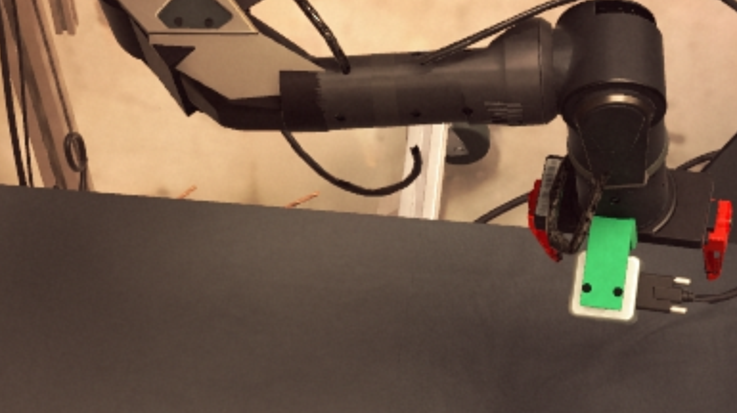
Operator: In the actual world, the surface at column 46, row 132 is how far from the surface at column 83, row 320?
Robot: approx 3.0 ft
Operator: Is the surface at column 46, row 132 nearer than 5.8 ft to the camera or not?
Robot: Nope.
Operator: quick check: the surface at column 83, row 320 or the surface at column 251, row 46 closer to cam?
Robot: Looks like the surface at column 251, row 46.
